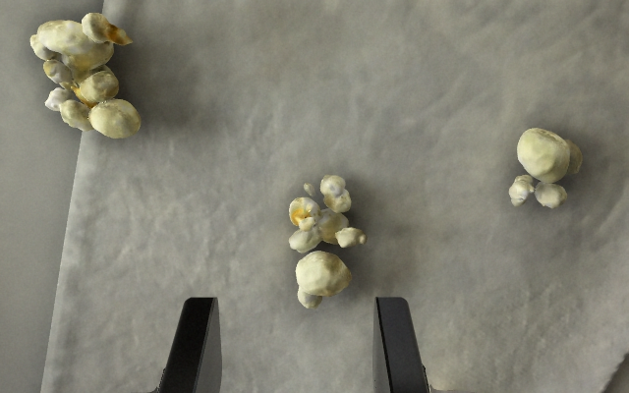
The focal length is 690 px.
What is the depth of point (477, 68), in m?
0.183
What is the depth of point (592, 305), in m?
0.215
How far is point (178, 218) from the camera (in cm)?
20.4
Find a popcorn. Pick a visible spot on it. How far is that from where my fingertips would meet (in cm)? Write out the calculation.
Where the fingertips would meet: pixel (298, 332), depth ≈ 15.0 cm
Popcorn: pixel (98, 38), depth ≈ 16.4 cm
Forward = object depth - fingertip depth = 16.4 - 15.0 = 1.4 cm
Right of the fingertips ≈ -4.8 cm
Down from the fingertips ≈ -6.7 cm
Distance = sqrt(forward^2 + right^2 + down^2) = sqrt(1.4^2 + (-4.8)^2 + (-6.7)^2) = 8.4 cm
